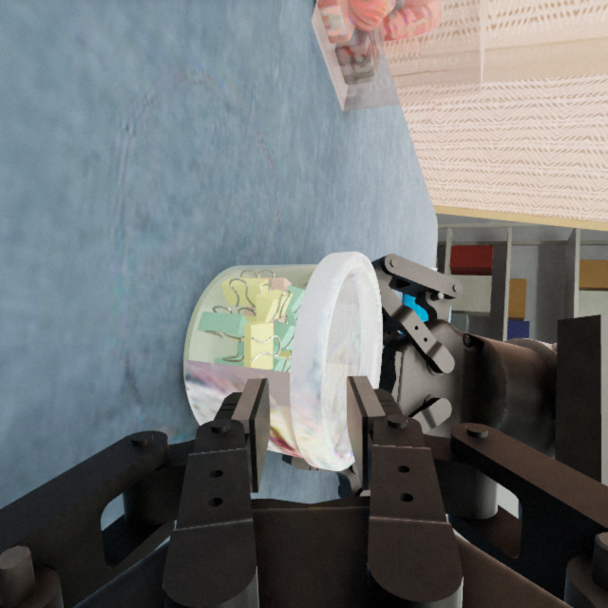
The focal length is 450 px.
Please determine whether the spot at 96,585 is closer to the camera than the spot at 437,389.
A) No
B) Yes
B
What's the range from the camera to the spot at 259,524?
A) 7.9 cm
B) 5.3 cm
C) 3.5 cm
A
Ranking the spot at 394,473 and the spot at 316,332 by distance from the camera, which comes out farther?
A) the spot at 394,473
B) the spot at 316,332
B
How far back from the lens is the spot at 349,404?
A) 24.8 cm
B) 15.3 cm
B
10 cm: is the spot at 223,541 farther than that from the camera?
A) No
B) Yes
A
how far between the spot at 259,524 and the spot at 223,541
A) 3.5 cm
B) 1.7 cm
B
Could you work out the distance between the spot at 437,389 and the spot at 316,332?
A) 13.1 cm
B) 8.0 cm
A
